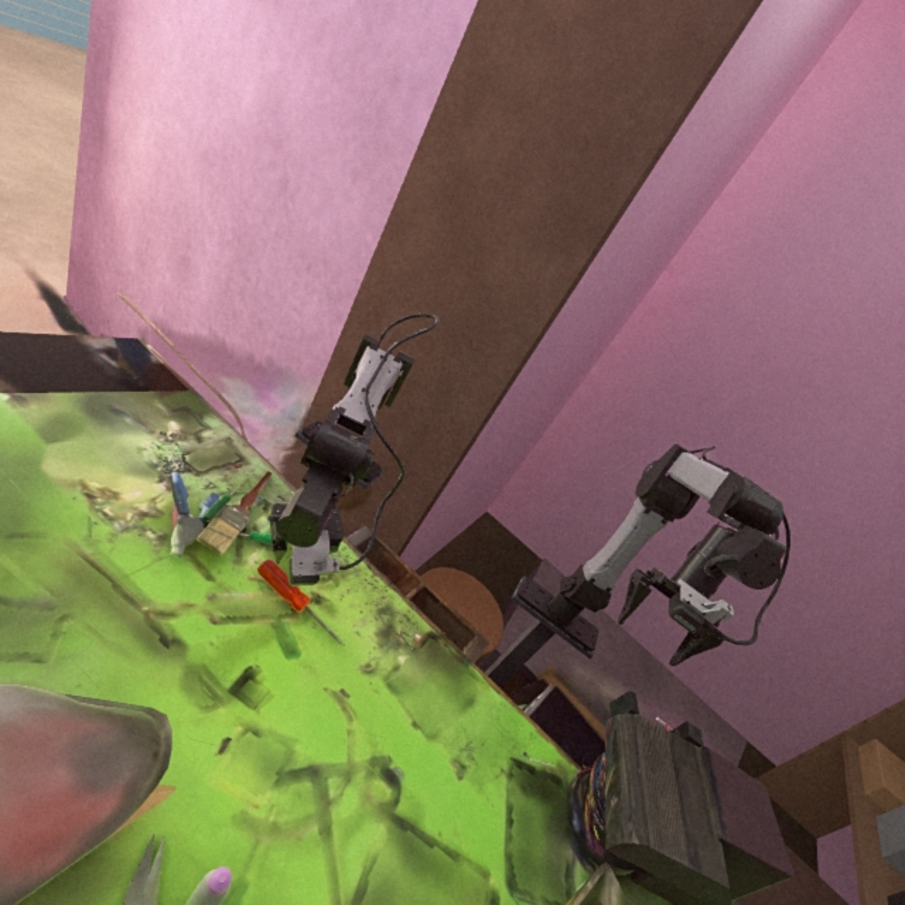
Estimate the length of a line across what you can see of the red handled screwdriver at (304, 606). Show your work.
Real size ~ 19.8 cm
Edges: (261, 563), (344, 646)
Size in pixels = sqrt((344 - 261)**2 + (646 - 563)**2) = 117 px
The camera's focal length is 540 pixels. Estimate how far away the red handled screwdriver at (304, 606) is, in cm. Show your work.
Distance = focal length * real size / size in pixels = 540 * 19.8 / 117 = 91.4 cm
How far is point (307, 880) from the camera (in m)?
0.664
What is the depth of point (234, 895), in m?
0.622
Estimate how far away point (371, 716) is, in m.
0.853
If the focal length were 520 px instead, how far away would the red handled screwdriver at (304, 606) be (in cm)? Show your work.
Distance = focal length * real size / size in pixels = 520 * 19.8 / 117 = 88.0 cm
